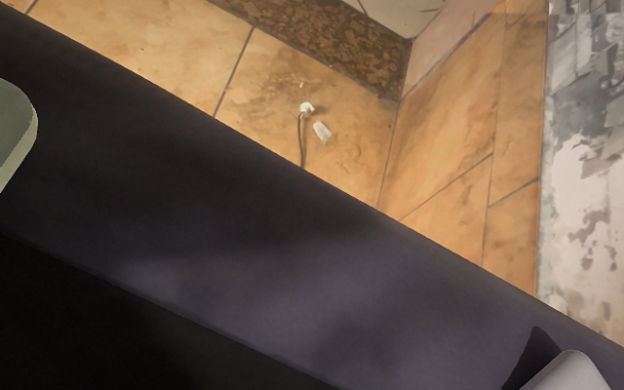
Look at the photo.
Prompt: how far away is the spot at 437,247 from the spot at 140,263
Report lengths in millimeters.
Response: I get 112 millimeters.

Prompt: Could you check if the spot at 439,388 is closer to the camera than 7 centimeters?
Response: no

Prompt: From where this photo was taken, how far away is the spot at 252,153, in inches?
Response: It's roughly 7.3 inches from the lens.

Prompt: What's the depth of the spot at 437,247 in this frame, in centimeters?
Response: Close to 21.3 centimeters.

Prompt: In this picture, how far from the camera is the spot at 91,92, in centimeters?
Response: 16.3 centimeters.

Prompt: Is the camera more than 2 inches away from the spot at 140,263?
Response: yes

